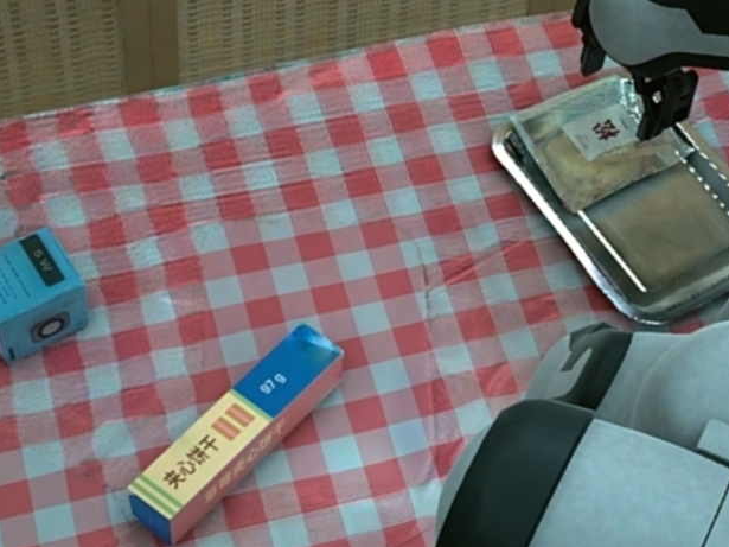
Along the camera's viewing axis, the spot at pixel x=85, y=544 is 4.9 feet out.
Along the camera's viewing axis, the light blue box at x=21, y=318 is 5.0 feet out.
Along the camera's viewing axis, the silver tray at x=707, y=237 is 5.6 feet out.
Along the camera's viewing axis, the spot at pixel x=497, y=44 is 5.9 feet out.
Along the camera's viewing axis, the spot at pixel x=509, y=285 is 5.4 feet out.
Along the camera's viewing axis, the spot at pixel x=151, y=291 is 5.3 feet out.
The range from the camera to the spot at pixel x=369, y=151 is 5.7 feet.
